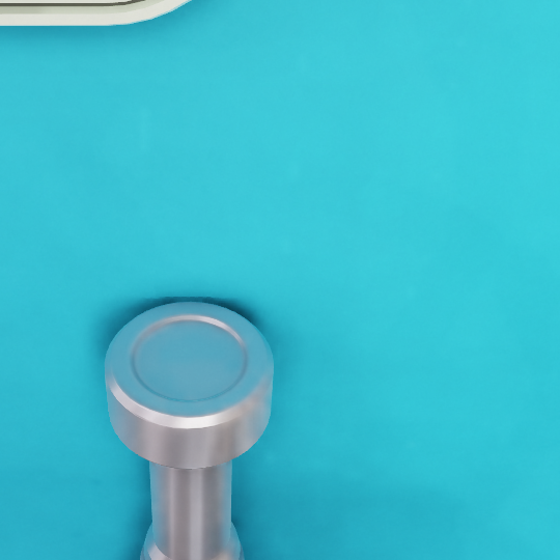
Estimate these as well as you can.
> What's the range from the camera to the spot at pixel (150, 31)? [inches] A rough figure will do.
4 in
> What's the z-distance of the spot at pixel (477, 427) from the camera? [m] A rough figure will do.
0.14 m
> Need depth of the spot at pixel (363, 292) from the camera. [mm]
123 mm
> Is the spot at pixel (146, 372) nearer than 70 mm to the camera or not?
no
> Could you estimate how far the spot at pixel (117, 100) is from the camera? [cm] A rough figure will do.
11 cm
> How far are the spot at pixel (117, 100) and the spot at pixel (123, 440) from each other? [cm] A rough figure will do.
3 cm
